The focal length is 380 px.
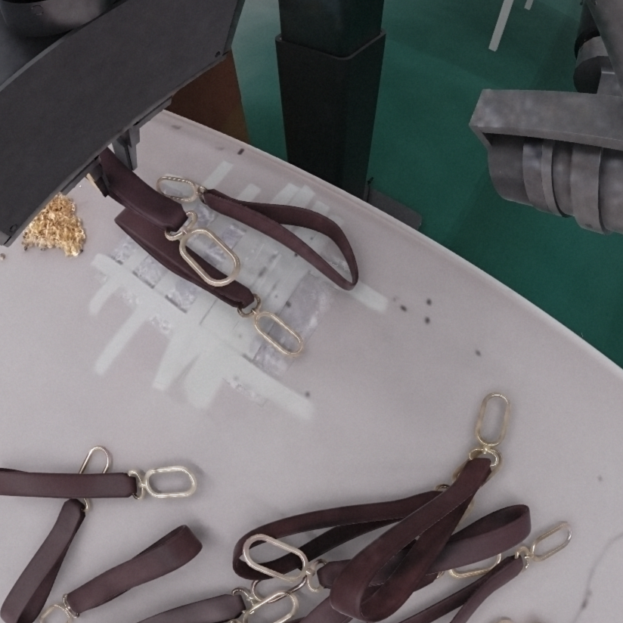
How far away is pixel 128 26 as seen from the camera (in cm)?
9.4

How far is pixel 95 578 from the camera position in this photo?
21.1cm

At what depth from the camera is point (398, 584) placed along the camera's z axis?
0.178 m

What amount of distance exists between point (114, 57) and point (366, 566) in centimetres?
24.2

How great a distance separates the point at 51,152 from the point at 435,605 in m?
0.343

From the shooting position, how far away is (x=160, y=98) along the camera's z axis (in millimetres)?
159

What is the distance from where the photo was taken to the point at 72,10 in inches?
2.74

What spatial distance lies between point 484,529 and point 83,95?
34.2 centimetres

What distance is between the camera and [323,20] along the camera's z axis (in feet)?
1.614

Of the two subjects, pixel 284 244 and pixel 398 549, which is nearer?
pixel 398 549

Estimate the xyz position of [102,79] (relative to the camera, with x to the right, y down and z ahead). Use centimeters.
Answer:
(-7.7, -8.5, 10.8)

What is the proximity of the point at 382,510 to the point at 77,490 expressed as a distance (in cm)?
22.6

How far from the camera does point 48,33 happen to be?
7.3 centimetres

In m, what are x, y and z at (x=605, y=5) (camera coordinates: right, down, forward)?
(0.085, -0.090, 0.062)

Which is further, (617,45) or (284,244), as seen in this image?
(284,244)

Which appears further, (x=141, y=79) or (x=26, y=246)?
(x=26, y=246)

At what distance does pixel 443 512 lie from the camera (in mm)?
192

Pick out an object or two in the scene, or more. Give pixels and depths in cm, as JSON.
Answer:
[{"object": "brown loop strap", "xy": [170, 549], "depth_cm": 20.5}]
